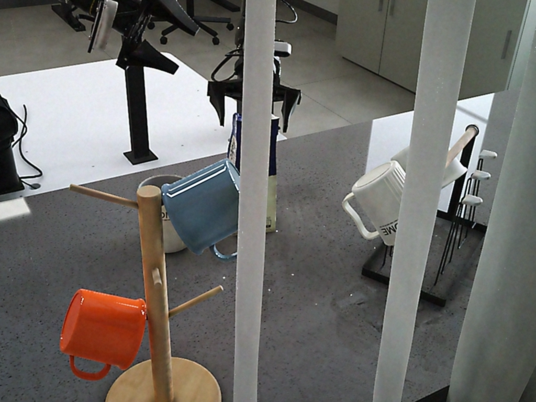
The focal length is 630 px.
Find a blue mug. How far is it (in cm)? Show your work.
Pixel: (211, 192)
Edge pixels: (194, 173), (231, 260)
Size in pixels = sqrt((231 - 194)**2 + (260 - 173)**2) = 95 px
Actual size ~ 9.1 cm
Depth = focal length * actual size / size in pixels = 630 * 9.1 / 95 = 60.3 cm
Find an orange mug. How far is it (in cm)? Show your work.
Pixel: (118, 330)
Edge pixels: (94, 380), (108, 294)
Size in pixels = sqrt((108 - 94)**2 + (380 - 294)**2) = 87 px
Actual size ~ 9.3 cm
Depth = focal length * actual size / size in pixels = 630 * 9.3 / 87 = 67.3 cm
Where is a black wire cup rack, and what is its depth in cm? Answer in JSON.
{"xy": [452, 212], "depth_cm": 106.0}
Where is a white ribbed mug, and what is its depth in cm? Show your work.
Pixel: (382, 189)
Edge pixels: (366, 239), (377, 166)
Size in pixels = sqrt((377 - 366)**2 + (239 - 166)**2) = 74 px
Actual size ~ 10.9 cm
Depth = focal length * actual size / size in pixels = 630 * 10.9 / 74 = 92.8 cm
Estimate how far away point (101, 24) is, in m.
0.832
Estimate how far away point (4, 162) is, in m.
1.179
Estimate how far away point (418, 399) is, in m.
0.741
